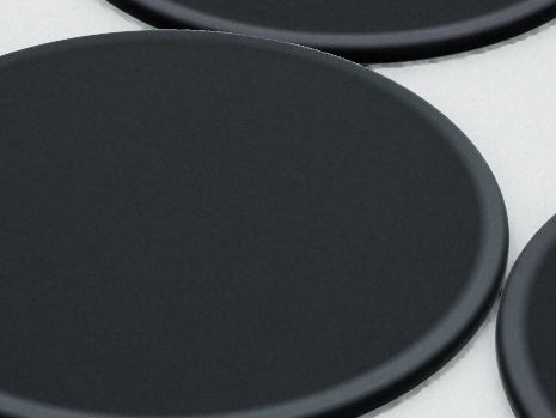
(1) How far is the spot at <293, 67> to the black coaster located at <304, 238>, in centimeters?
Solution: 5.0 cm
(2) What is the Euclidean distance between the spot at <324, 175> and the spot at <547, 373>, in centimeters?
Solution: 6.1 cm
(3) Can you measure the spot at <153, 322> to the spot at <40, 78>, in centimeters?
Solution: 7.2 cm
(4) Give the 3D distance separating the spot at <29, 294> and the spot at <434, 183>. [centimeters]
Solution: 7.2 cm
(5) Quick one: depth of the black coaster located at <304, 238>, in centimeters?
Solution: 46.6 cm
